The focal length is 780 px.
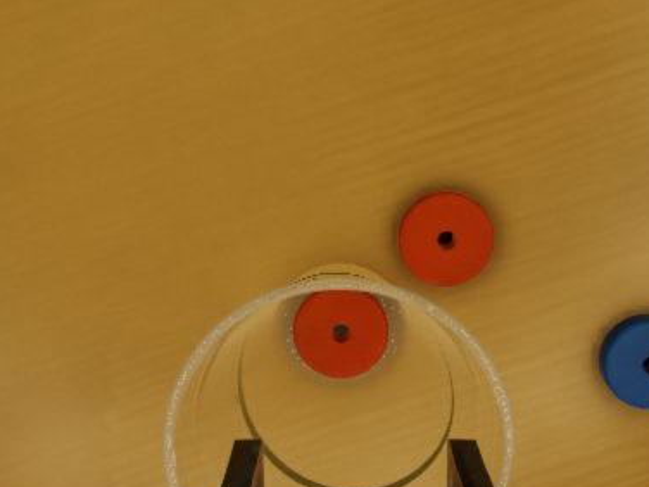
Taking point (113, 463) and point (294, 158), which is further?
point (113, 463)

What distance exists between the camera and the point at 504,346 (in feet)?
1.060

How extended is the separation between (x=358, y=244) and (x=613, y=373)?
0.377 feet

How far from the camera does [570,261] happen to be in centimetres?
31.5

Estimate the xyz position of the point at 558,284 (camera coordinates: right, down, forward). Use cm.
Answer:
(9.5, 1.6, 31.7)

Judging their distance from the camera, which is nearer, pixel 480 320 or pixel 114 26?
pixel 114 26

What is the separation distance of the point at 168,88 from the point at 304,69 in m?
0.054

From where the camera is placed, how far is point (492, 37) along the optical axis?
29.7cm

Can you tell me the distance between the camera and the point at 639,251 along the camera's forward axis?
1.029 feet

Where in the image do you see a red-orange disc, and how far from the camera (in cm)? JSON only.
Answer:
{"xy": [434, 209], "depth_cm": 30.2}

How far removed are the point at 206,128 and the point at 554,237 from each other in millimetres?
147

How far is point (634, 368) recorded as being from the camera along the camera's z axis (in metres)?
0.314

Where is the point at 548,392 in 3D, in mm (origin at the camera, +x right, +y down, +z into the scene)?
(93, 62, 327)

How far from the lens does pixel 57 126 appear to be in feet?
1.006

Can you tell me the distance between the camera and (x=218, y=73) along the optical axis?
0.989 feet

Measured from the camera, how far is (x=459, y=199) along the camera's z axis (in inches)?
11.85

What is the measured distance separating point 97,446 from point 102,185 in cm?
11.0

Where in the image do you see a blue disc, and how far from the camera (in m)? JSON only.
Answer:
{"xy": [613, 361], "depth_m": 0.314}
